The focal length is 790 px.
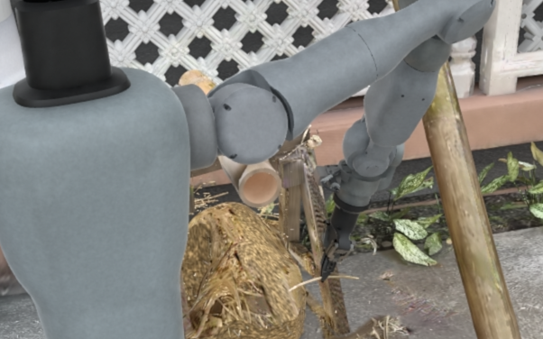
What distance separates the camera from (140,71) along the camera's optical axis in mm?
1001

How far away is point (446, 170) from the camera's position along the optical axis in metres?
1.670

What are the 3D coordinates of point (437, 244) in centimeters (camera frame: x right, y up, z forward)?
(44.7, -20.3, 213.0)

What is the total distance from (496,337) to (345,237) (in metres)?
0.402

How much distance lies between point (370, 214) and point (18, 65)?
3.455ft

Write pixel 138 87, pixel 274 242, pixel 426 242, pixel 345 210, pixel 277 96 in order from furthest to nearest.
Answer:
pixel 426 242 > pixel 274 242 > pixel 345 210 > pixel 277 96 > pixel 138 87

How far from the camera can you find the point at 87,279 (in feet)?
3.087

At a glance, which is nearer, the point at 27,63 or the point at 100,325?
the point at 27,63

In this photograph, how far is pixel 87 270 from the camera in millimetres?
936

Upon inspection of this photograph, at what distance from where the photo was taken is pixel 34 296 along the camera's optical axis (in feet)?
3.151

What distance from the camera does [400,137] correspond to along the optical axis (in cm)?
132.0

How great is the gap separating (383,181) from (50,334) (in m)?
0.693

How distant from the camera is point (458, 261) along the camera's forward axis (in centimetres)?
165.9

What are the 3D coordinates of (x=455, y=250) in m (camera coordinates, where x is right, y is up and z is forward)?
(0.386, -0.170, 1.667)

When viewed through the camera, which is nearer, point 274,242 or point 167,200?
point 167,200

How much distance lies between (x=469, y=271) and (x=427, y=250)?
19.05 inches

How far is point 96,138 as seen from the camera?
2.868ft
